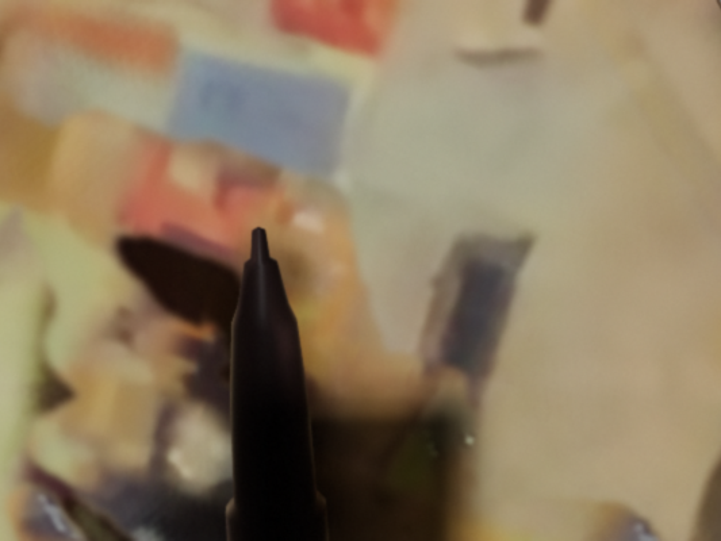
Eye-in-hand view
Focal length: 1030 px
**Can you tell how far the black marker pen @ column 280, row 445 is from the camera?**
About 12.3cm

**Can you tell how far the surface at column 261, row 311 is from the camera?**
About 12.1cm

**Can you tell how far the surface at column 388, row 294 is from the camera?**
About 12.8cm

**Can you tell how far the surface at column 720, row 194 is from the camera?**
About 12.2cm

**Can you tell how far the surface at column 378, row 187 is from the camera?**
About 12.4cm

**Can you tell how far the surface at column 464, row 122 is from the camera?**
About 12.1cm

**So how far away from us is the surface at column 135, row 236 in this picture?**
About 12.8cm

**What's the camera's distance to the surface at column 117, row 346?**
About 13.3cm

